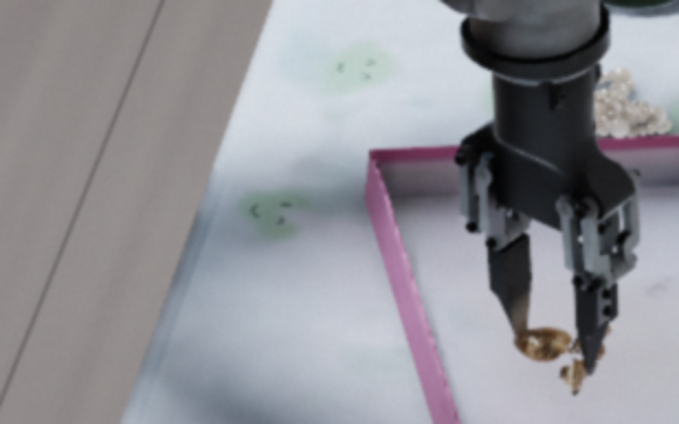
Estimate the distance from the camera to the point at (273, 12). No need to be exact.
3.1 meters, roughly.
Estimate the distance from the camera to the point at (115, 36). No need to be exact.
4.2 meters, roughly.
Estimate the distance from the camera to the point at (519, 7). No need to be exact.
2.5 meters, roughly.
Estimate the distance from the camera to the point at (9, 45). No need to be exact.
4.2 meters, roughly.
